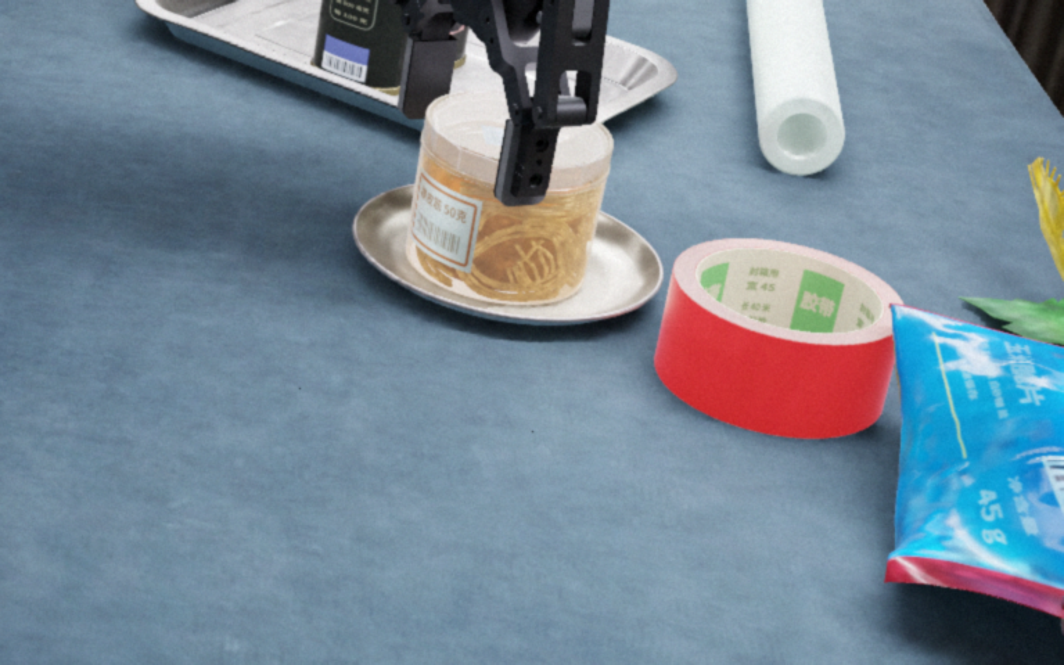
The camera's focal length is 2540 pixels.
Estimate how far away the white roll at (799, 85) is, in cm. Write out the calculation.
Real size: about 4.3 cm
Opposite edges: (755, 89), (836, 82)
Size in the image = sqrt((836 - 755)^2 + (89 - 82)^2) = 81 px
Distance = focal length * real size / size in the image = 2540 * 4.3 / 81 = 134.8 cm
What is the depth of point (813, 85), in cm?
130.9
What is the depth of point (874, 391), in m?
1.062
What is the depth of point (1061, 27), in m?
2.025
